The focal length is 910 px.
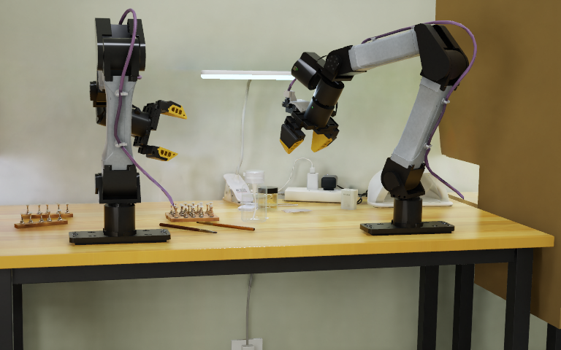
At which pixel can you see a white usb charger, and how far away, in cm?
[312, 173], 240.4 cm

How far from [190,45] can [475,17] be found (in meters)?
0.736

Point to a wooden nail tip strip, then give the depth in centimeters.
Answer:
(32,224), 196.8 centimeters

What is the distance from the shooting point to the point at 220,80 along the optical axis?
237.7 cm

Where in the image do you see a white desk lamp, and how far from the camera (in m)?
[231, 184], 2.348 m

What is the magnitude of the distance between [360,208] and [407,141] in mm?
398

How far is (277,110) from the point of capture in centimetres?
242.7

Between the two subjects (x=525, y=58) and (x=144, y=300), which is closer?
(x=525, y=58)

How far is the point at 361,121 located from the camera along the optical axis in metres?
2.493

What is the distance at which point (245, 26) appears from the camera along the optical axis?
7.793 ft

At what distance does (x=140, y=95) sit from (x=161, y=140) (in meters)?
0.126

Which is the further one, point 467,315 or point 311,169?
point 467,315

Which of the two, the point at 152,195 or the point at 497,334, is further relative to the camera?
the point at 497,334

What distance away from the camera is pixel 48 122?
2.277 meters

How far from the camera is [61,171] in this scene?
2300 millimetres

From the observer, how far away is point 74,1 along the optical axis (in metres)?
2.256

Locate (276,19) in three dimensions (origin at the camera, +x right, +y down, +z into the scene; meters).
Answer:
(-0.011, -0.409, 2.395)

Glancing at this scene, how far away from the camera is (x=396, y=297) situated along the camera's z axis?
2.587m

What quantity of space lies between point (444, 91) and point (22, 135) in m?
1.049

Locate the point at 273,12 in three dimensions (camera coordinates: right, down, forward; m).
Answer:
(-0.018, -0.427, 2.390)

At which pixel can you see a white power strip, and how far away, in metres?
(301, 195), 2.379 metres
